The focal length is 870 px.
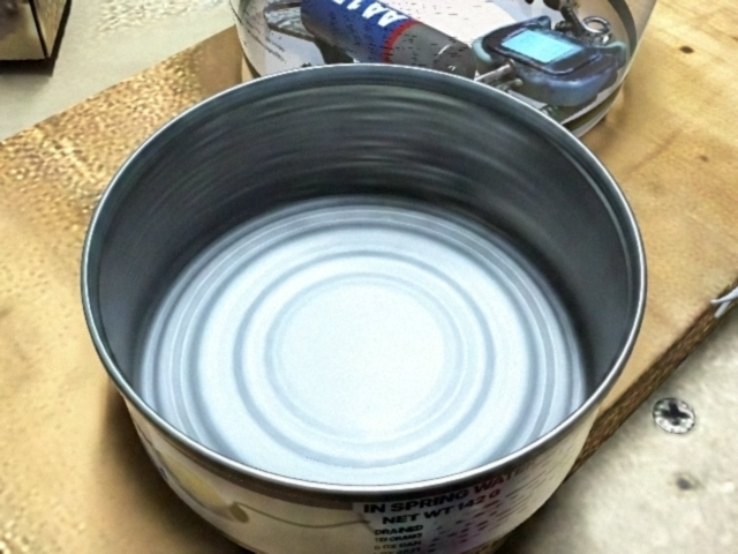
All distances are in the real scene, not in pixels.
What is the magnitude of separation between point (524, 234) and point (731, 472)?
0.199ft

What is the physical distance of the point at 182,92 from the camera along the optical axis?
0.694 ft

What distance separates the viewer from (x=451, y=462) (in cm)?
14.7

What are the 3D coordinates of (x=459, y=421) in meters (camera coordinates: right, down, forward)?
(0.016, 0.025, 0.151)

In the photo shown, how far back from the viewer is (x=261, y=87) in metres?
0.161

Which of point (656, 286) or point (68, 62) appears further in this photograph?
point (68, 62)

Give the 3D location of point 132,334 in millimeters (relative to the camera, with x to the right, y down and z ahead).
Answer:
(-43, 10, 158)

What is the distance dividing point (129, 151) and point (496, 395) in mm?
101

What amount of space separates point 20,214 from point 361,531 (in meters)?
0.108

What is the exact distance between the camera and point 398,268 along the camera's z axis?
17.3 centimetres

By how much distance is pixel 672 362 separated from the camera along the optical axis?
17.6 centimetres

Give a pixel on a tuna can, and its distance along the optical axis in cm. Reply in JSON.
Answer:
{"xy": [467, 264], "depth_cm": 17.4}

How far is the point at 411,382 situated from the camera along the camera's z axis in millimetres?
156

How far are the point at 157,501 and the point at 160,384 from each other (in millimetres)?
22

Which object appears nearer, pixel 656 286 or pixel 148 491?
pixel 148 491

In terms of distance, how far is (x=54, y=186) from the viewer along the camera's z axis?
19.0 centimetres

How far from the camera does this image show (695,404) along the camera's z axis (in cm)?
17.9

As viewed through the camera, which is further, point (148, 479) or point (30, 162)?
point (30, 162)
